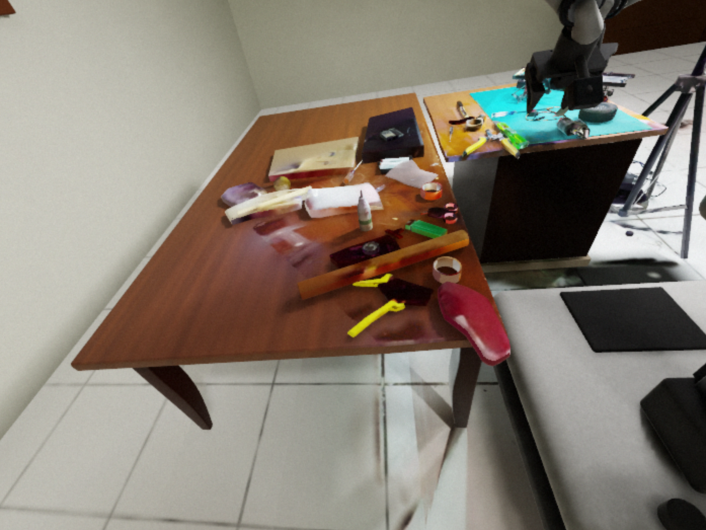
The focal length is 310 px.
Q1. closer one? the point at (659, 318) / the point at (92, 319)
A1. the point at (659, 318)

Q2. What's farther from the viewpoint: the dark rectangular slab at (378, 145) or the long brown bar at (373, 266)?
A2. the dark rectangular slab

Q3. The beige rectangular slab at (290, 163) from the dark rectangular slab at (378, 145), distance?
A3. about 24.8 centimeters

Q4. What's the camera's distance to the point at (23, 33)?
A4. about 94.8 centimeters

